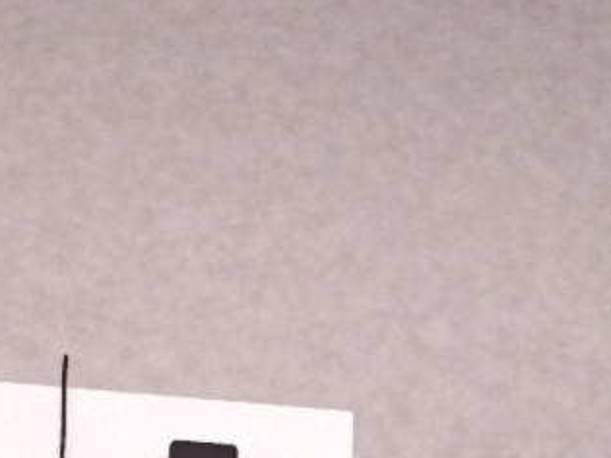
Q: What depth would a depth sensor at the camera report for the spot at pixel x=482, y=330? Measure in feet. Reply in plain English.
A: About 10.9 feet.
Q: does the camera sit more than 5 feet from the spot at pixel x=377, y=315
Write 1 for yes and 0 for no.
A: 1
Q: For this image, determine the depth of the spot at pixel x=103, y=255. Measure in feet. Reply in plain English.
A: I'd say 10.9 feet.
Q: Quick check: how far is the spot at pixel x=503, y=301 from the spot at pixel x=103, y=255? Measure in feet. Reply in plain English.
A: Straight line: 1.5 feet.
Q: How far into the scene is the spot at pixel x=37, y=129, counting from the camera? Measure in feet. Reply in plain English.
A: Roughly 11.3 feet from the viewpoint.
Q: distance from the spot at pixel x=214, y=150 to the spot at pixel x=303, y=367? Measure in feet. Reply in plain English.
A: I get 1.1 feet.
